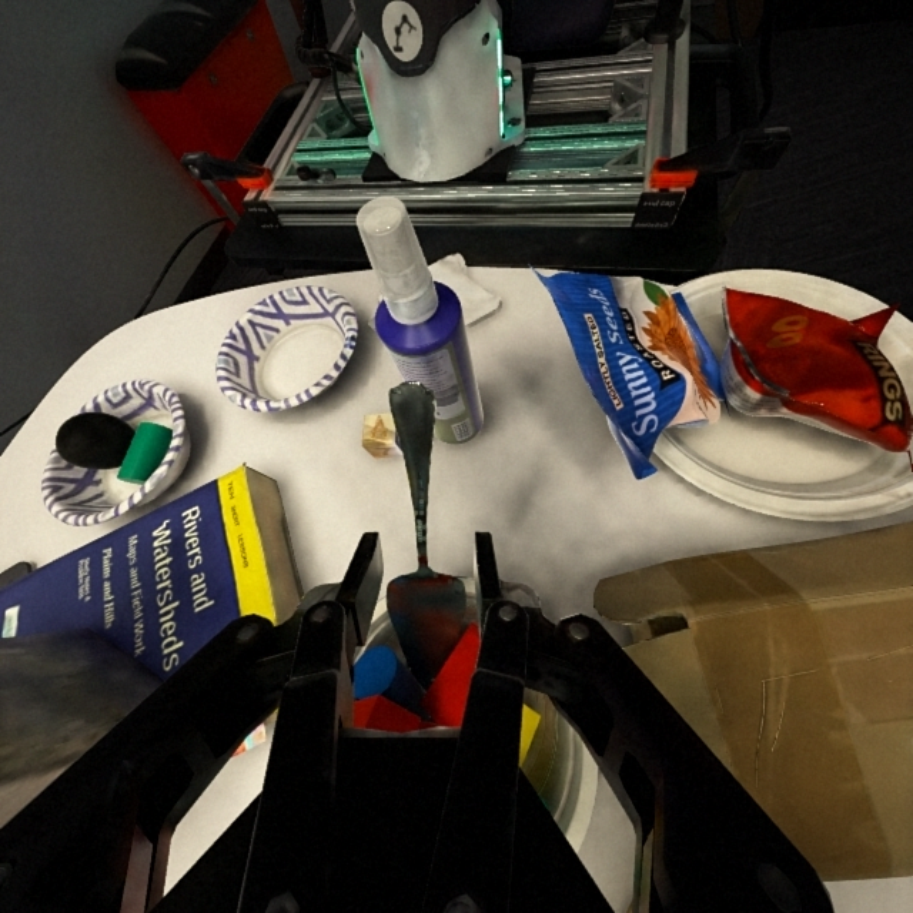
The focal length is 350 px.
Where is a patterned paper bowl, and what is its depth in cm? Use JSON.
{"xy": [270, 361], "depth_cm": 38.6}
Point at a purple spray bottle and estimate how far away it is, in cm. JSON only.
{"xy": [428, 320], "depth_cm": 18.8}
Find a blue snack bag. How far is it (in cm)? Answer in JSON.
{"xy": [652, 393], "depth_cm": 21.3}
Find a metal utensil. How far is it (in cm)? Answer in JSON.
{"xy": [437, 622], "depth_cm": 21.9}
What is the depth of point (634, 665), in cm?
8.5
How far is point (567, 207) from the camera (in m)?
0.363
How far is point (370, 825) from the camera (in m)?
0.061
